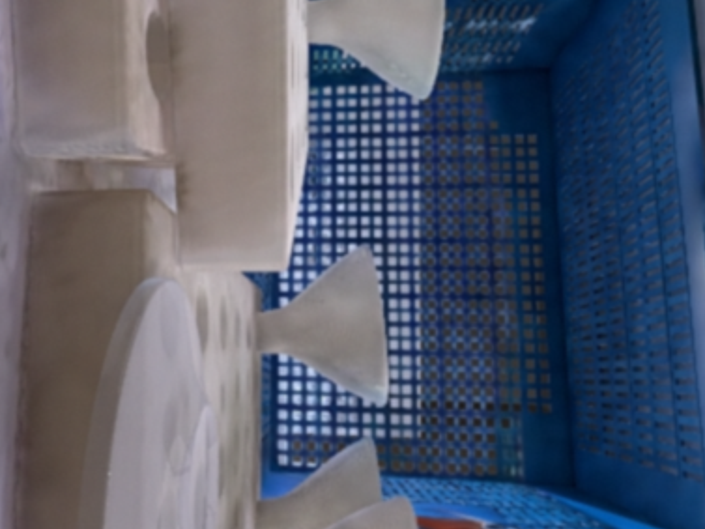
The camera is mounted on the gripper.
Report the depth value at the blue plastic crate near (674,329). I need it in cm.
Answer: about 70.2 centimetres
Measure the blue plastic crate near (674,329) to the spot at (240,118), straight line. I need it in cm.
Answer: about 60.2 centimetres
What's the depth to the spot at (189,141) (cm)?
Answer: about 20.6 centimetres
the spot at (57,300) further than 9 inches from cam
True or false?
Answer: false
